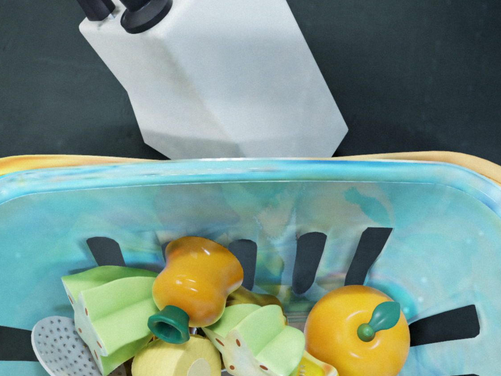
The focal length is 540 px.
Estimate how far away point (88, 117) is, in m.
0.355
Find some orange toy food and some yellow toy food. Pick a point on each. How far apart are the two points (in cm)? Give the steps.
Orange toy food: pixel (189, 281), depth ≈ 23.2 cm
Yellow toy food: pixel (173, 365), depth ≈ 23.9 cm
Offset in the image plane ≈ 3.9 cm
Depth offset = 23.9 - 23.2 = 0.7 cm
Straight-line distance = √(offset in the image plane² + depth offset²) = √(3.9² + 0.7²) = 4.0 cm
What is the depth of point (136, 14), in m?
0.221
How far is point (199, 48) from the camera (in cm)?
23.5
